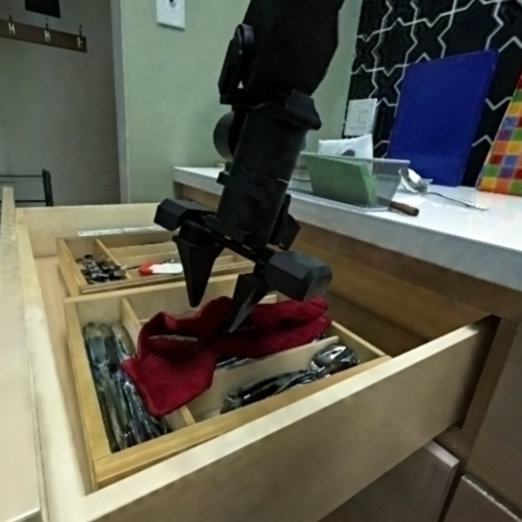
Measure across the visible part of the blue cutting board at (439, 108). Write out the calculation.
Actual size ≈ 23.1 cm
Opposite edges: (399, 97), (478, 120)
Size in the image = √((478 − 399)² + (120 − 97)²) = 82 px
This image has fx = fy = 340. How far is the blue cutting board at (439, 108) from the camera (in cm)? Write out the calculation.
Depth = focal length × actual size ÷ size in the image = 340 × 23.1 ÷ 82 = 95.8 cm
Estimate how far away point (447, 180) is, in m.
0.888
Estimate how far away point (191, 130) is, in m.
0.933
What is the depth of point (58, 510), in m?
0.157
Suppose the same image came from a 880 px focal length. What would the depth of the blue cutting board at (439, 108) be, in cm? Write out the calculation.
Depth = focal length × actual size ÷ size in the image = 880 × 23.1 ÷ 82 = 247.9 cm
